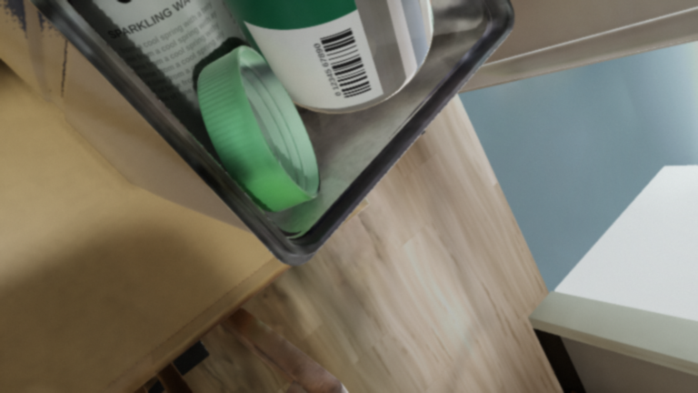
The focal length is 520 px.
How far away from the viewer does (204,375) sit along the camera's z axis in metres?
1.296

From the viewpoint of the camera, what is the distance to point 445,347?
5.557 ft

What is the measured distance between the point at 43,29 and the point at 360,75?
12.3 centimetres

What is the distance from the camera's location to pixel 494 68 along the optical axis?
1.336 m

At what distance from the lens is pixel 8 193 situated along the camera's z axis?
0.433 m

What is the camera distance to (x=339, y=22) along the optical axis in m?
0.174

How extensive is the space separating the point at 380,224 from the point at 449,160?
1.094 ft

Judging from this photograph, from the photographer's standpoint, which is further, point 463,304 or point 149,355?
point 463,304

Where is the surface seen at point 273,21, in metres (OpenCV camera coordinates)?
(-0.026, -0.059, 0.176)

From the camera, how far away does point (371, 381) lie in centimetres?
154.9

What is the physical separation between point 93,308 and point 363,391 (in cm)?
120.0

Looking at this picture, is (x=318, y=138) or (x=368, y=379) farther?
(x=368, y=379)

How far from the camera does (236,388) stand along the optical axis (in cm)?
133.9

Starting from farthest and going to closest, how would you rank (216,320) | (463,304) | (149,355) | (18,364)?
(463,304) > (216,320) > (149,355) > (18,364)

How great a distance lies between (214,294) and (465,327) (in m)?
1.366

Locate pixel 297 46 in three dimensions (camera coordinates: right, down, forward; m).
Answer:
(-0.018, -0.053, 0.184)

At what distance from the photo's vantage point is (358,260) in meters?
1.519

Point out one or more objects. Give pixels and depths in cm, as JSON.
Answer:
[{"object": "green lid", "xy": [272, 153], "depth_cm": 16.8}]
